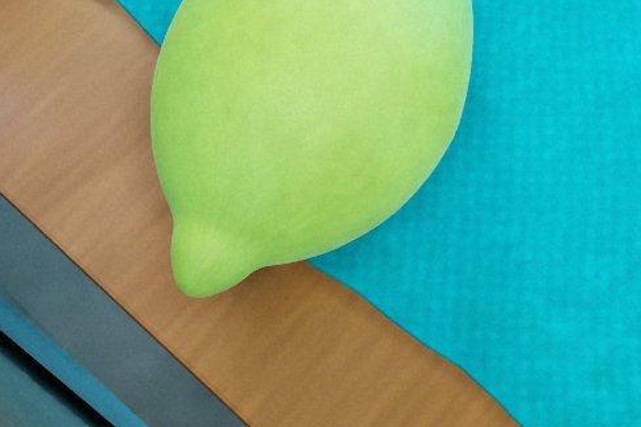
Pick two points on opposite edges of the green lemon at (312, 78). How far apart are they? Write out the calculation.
Real span ≈ 5.1 cm
Endpoints: (151, 139), (473, 18)
Span in the image = √((473 − 151)² + (139 − 18)²) = 344 px
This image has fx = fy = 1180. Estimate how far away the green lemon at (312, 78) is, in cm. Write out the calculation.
Depth = focal length × real span / span in the image = 1180 × 5.1 / 344 = 17.5 cm
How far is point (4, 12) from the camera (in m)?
0.221
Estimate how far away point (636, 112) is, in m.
0.215
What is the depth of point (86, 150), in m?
0.210
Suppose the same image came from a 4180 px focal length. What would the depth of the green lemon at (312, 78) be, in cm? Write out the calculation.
Depth = focal length × real span / span in the image = 4180 × 5.1 / 344 = 62.0 cm
